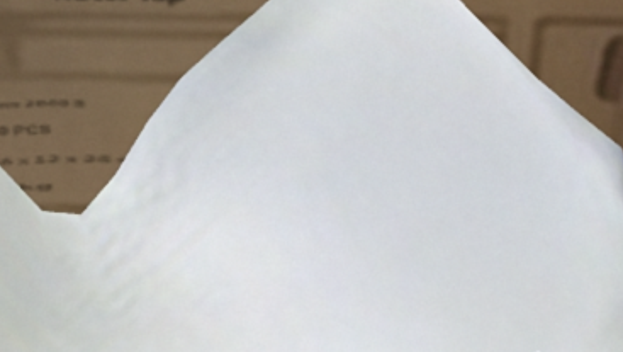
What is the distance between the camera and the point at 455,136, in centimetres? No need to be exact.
11
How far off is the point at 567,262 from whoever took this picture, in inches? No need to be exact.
4
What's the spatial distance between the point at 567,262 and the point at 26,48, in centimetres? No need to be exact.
32
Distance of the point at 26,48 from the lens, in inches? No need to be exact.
16
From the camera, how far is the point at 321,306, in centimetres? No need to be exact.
10
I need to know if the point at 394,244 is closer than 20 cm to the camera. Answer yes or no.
yes
